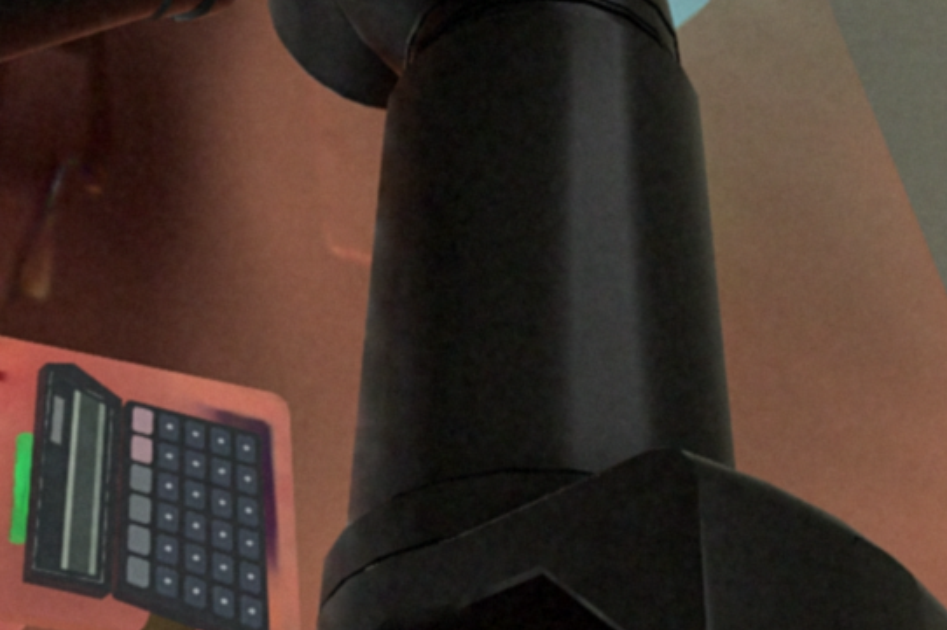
**Give your best guess for how wide the calculator is.
[A] 0.14 m
[B] 0.21 m**
[B]

**i need the depth for the calculator
[A] 0.36 m
[B] 1.22 m
[C] 0.66 m
[D] 0.19 m**
[B]

